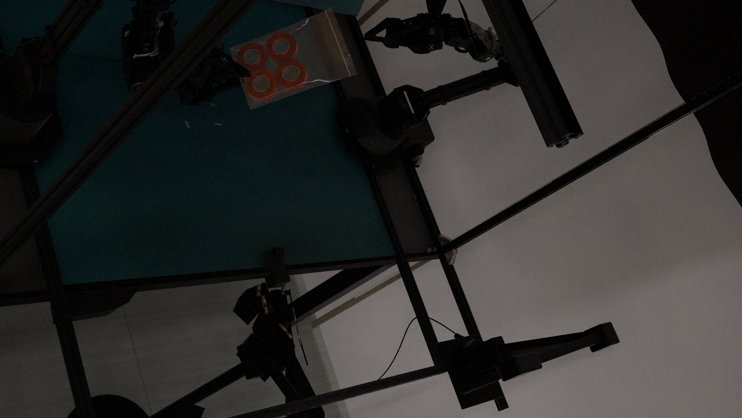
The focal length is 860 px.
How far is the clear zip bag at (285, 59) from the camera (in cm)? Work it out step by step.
Actual size: about 19.2 cm
Opposite edges: (249, 72), (344, 40)
Apparent size = sqrt((344 - 249)^2 + (72 - 40)^2) = 100 px
Depth = focal length * actual size / apparent size = 860 * 19.2 / 100 = 165.1 cm
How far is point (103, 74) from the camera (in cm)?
170.4
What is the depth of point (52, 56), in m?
1.344
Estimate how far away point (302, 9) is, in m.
2.246
